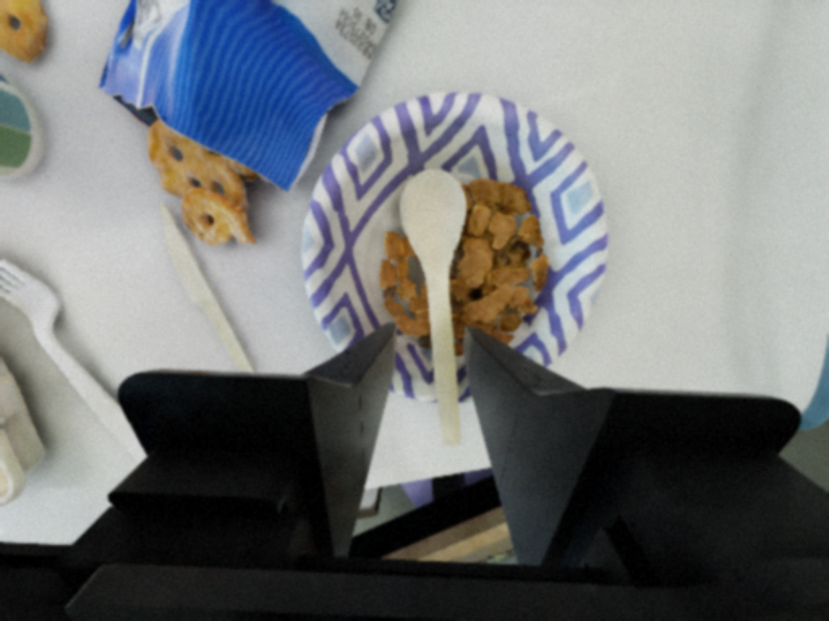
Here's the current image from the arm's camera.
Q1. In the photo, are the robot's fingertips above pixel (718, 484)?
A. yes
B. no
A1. A

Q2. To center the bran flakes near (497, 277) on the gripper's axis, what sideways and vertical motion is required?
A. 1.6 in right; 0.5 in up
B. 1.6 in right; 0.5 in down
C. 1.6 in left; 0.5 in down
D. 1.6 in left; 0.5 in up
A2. A

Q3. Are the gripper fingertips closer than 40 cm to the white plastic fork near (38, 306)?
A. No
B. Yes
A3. B

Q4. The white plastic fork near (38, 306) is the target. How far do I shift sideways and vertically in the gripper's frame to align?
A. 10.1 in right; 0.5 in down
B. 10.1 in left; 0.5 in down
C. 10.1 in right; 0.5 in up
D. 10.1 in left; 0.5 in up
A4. B

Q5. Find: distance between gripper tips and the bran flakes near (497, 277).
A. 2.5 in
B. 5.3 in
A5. A

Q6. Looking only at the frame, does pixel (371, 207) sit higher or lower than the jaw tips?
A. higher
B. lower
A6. A

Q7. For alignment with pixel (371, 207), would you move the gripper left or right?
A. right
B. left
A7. B

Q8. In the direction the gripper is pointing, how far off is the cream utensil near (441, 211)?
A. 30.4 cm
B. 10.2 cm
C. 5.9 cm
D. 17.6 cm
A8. C

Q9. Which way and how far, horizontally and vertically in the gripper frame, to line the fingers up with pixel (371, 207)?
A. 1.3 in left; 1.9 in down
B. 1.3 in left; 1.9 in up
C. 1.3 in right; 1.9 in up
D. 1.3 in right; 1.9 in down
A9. B

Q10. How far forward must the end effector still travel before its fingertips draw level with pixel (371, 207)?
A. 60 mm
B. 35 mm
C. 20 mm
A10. A

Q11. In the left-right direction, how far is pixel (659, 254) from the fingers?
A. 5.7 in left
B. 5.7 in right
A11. B

